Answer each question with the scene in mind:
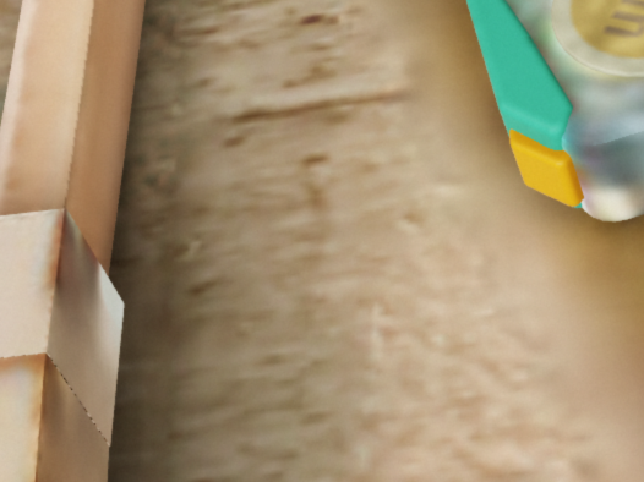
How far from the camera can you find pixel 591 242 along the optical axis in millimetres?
465

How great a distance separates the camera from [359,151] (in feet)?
1.637

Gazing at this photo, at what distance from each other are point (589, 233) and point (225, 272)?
85mm

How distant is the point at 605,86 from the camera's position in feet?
1.471

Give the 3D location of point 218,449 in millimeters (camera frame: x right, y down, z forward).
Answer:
(-23, 45, 458)

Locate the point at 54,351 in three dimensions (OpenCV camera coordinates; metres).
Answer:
(-0.052, 0.022, 0.408)

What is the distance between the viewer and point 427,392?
0.452 meters

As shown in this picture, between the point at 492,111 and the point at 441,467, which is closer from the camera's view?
the point at 441,467

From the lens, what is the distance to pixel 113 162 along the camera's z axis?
508mm

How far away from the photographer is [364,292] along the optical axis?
1.552 ft

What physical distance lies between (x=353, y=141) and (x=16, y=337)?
0.398 feet

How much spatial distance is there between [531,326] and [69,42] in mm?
134

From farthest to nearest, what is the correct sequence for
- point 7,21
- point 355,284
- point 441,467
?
1. point 7,21
2. point 355,284
3. point 441,467

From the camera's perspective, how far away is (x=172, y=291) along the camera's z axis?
48.8cm

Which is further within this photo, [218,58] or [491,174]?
[218,58]

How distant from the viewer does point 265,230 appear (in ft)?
1.613

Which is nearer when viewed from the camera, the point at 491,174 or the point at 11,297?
the point at 11,297

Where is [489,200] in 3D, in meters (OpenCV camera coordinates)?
(0.038, -0.009, 0.480)

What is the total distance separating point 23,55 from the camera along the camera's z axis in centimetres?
50.6

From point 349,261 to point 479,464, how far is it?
0.065m

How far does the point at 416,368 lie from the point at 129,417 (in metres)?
0.066

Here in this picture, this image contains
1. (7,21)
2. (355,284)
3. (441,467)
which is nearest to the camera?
(441,467)

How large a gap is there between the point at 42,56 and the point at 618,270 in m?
0.148
